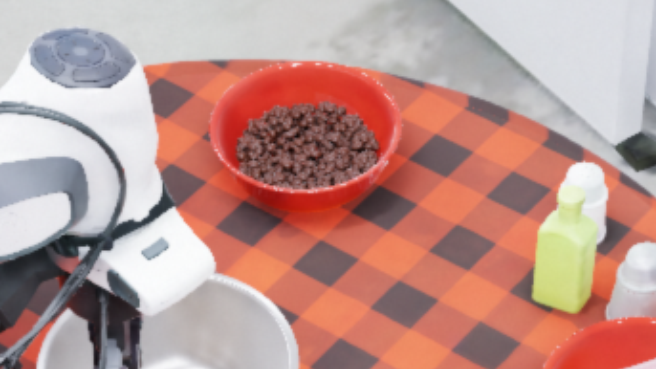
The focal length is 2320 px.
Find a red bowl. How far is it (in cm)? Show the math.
Pixel: (328, 75)
Endpoints: (210, 136), (399, 136)
Apparent size = 399 - 210 = 189 px
Physical size ≈ 16.0 cm
Depth = focal length × physical size / apparent size = 2320 × 16.0 / 189 = 196.4 cm
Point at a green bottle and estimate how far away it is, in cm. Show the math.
Pixel: (559, 266)
Endpoints: (537, 245), (594, 251)
Apparent size = √((594 - 537)² + (251 - 245)²) = 57 px
Physical size ≈ 4.5 cm
Depth = focal length × physical size / apparent size = 2320 × 4.5 / 57 = 183.2 cm
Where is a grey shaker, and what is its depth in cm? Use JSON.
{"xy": [645, 285], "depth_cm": 184.1}
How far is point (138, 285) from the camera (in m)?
1.591
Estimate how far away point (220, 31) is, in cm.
324.5
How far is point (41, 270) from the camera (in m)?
1.638
